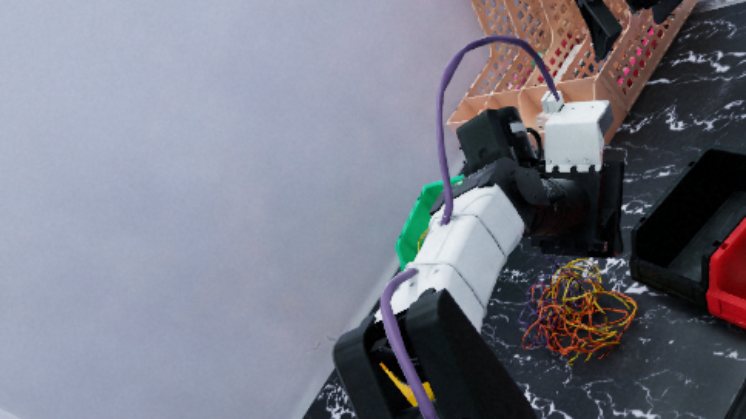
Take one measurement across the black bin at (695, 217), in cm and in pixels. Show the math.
Real span ≈ 18.7 cm
Opposite edges: (657, 290), (741, 148)
Apparent span = √((741 - 657)² + (290 - 148)²) = 165 px
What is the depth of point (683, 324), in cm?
83.2
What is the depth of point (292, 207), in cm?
126.2
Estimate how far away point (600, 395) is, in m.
0.859
